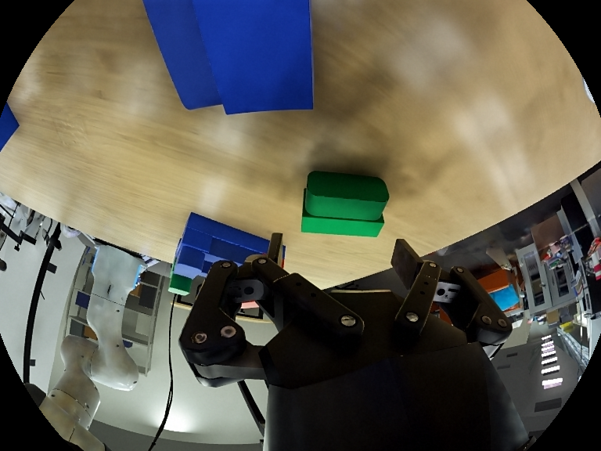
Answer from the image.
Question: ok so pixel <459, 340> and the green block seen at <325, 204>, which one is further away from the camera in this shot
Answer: The green block seen at <325, 204>.

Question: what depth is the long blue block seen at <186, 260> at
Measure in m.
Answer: 0.202 m.

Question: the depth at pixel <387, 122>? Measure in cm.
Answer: 11.5 cm.

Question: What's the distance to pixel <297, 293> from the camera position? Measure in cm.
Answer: 8.3 cm.

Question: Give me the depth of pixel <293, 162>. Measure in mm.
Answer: 153 mm.

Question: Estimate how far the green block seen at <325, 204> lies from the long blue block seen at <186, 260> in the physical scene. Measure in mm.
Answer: 151 mm.

